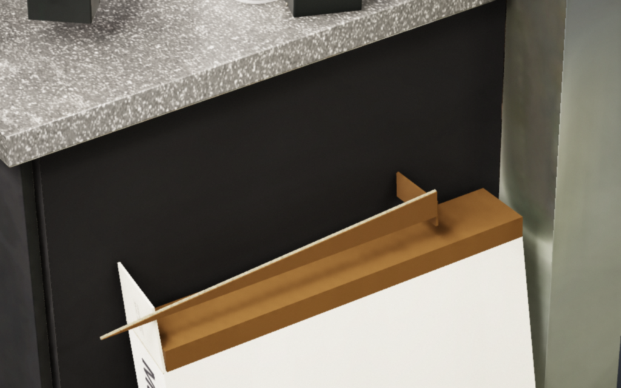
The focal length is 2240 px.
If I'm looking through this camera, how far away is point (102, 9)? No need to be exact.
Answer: Roughly 2.4 m
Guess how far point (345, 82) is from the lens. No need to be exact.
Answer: Roughly 2.4 m
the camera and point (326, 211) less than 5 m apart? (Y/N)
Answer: Y
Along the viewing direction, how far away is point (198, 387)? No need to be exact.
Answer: Roughly 2.3 m
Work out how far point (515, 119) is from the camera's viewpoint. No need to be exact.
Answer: Roughly 2.5 m
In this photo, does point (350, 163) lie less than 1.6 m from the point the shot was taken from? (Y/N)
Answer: N
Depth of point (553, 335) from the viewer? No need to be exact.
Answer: Roughly 2.6 m
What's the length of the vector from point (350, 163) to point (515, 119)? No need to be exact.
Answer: Roughly 0.2 m
